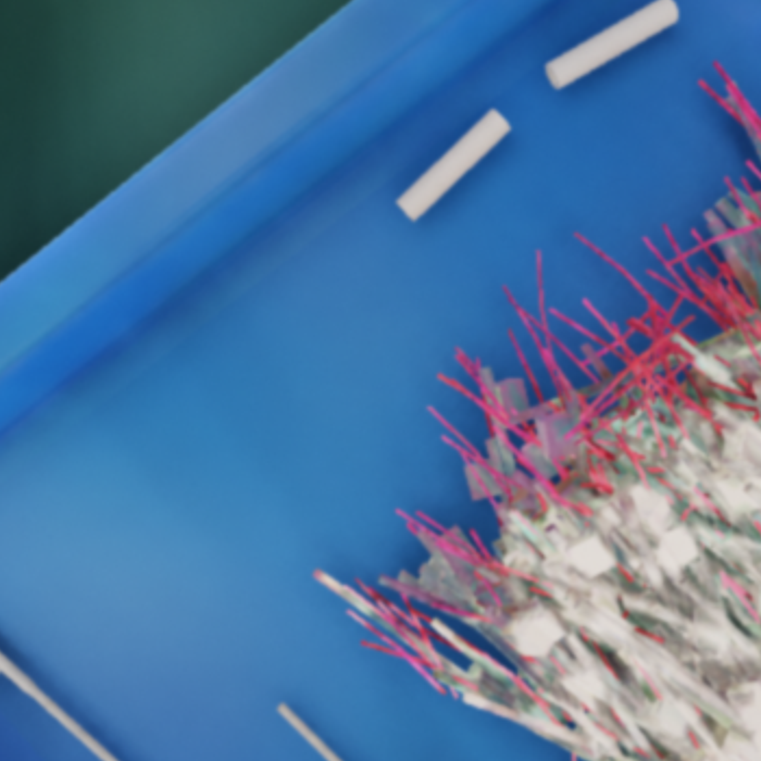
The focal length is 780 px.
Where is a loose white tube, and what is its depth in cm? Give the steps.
Pixel: (464, 159)
Edges: (404, 211), (503, 117)
Size in pixels = sqrt((503 - 404)^2 + (211 - 117)^2) = 137 px
Real size ≈ 3.1 cm
Depth = focal length * real size / size in pixels = 780 * 3.1 / 137 = 17.6 cm
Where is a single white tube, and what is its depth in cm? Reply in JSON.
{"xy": [601, 51], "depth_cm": 17.9}
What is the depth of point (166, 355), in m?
0.20
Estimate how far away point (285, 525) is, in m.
0.20
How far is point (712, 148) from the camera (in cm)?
18.9
